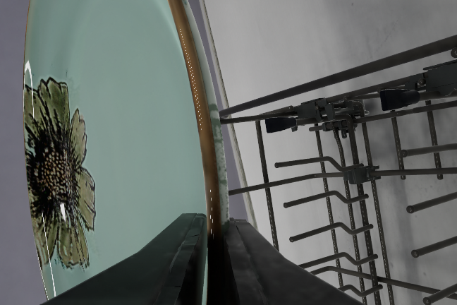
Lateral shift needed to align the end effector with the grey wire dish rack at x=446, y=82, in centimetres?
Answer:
12.7 cm to the right.
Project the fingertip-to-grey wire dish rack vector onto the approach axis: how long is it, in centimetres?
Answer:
12.9 cm.
